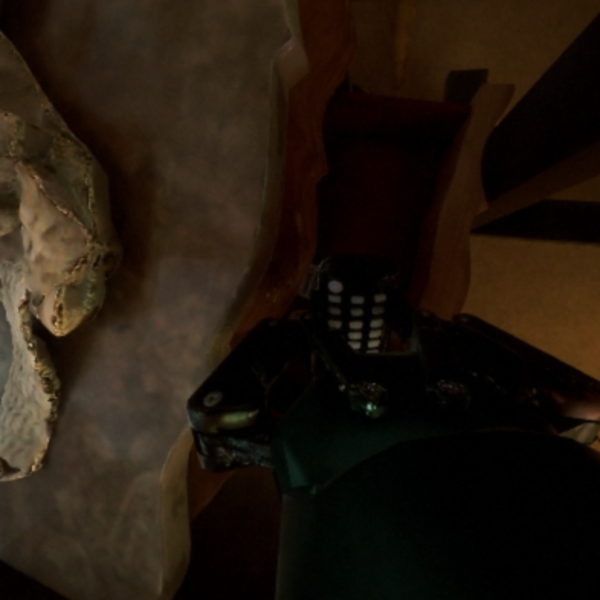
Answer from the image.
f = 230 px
- the depth at the spot at pixel (138, 170)? Measure in centimeters. Roughly is fine.
= 14
- the depth at the spot at pixel (57, 214)? Measure in centimeters. Roughly is fine.
= 12
- the depth at the spot at pixel (353, 37)? Measure in centimeters. Roughly is fine.
= 18
- the depth at the spot at pixel (561, 235)? Measure in centimeters. Roughly is fine.
= 39
- the depth at the spot at pixel (226, 414)? Measure in centimeters. Roughly is fine.
= 7
- the depth at the spot at pixel (583, 61)? Measure in centimeters. Roughly is fine.
= 14
- Is the separation between the spot at pixel (319, 138) and the camera under 8.9 cm? Return a boolean.
= False
